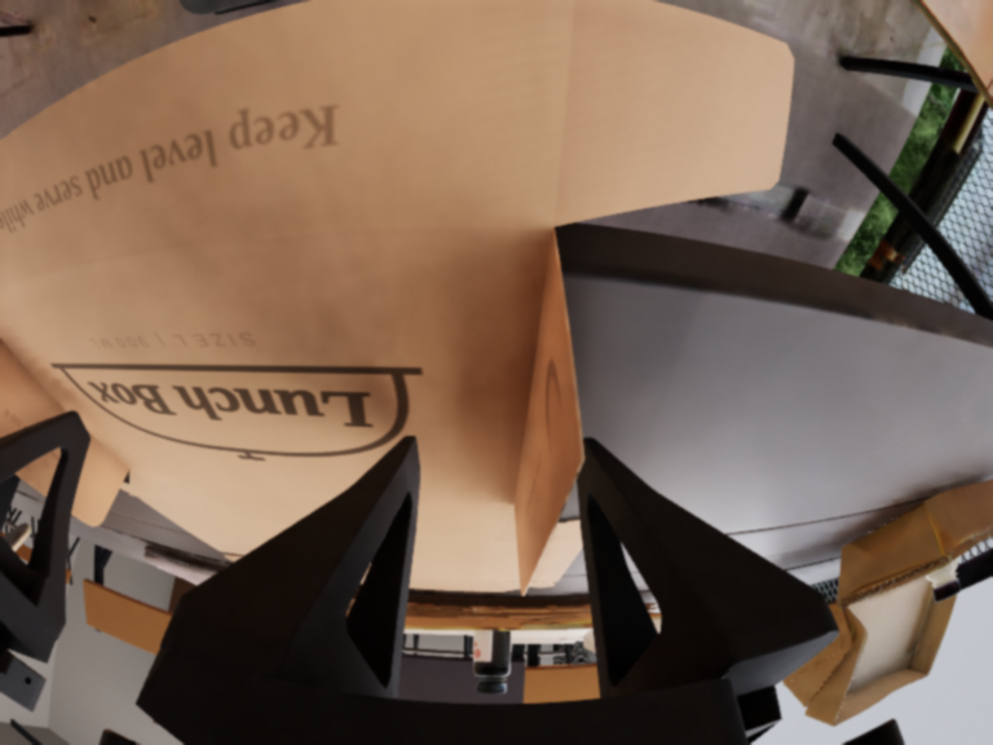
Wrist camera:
Would the tool's pointing direction hit within 20 mm of the surface at (453, 488)? Return a boolean. false
Estimate the left/right move needed to align the gripper with the surface at (184, 541). Probably 274 mm to the left.
Estimate the straight-line distance from the gripper tips to the surface at (283, 520). 147 mm.
How far should I advance the hand so its fingertips are level with the surface at (453, 488)? Something like 20 mm.
